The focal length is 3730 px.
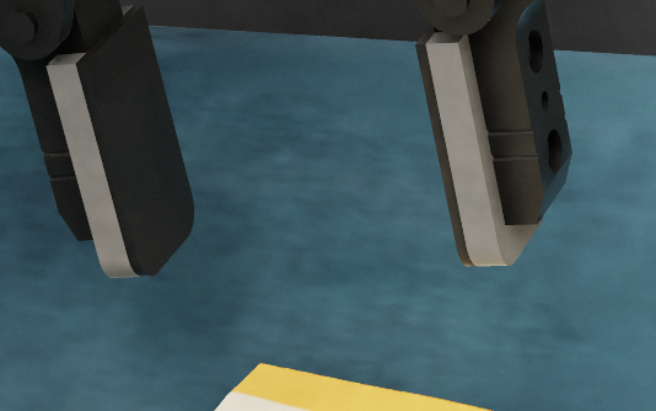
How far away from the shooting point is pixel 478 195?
541 millimetres

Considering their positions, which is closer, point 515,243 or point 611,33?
point 515,243

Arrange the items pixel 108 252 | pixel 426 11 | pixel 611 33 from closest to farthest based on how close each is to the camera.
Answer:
1. pixel 426 11
2. pixel 108 252
3. pixel 611 33

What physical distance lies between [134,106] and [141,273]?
26mm

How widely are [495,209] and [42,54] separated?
72 mm

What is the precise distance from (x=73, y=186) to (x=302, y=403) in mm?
50

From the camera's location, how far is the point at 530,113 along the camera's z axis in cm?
53.8

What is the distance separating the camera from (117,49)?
565 millimetres

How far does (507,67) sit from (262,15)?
1.023ft

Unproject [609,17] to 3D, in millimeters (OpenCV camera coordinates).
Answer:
(63, -42, 830)

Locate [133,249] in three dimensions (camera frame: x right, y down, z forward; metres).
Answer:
(-0.030, 0.007, 0.567)

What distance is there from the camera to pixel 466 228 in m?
0.545

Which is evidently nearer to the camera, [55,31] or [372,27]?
[55,31]

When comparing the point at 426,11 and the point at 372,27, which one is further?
the point at 372,27

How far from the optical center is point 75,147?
22.16 inches

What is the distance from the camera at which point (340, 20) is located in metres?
0.841

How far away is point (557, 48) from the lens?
0.836m

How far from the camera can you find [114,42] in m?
0.565

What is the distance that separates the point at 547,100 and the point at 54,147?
7.8cm

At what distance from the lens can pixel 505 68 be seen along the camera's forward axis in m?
0.535

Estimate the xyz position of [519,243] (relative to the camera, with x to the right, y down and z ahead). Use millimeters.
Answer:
(28, 6, 552)

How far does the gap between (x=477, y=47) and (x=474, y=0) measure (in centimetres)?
1.1

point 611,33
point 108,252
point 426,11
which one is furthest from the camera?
point 611,33
